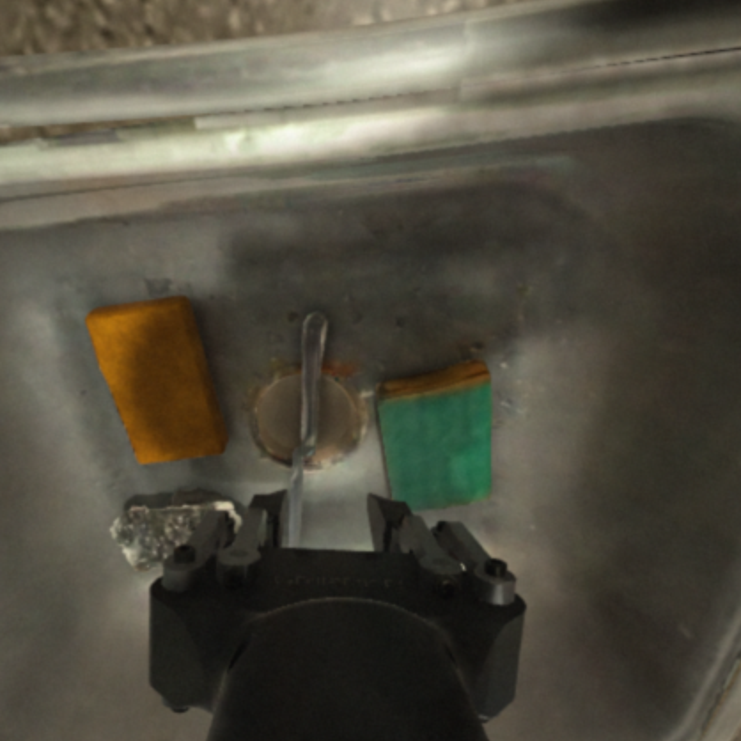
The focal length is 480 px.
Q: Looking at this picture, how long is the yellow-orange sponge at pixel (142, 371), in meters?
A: 0.111 meters
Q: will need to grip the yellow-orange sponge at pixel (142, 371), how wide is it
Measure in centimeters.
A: 6.6 centimeters
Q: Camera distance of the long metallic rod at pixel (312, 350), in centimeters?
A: 30.3 centimeters
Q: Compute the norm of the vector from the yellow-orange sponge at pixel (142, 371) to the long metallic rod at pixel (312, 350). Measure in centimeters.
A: 10.8 centimeters
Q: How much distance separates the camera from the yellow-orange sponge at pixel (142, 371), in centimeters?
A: 30.0 centimeters
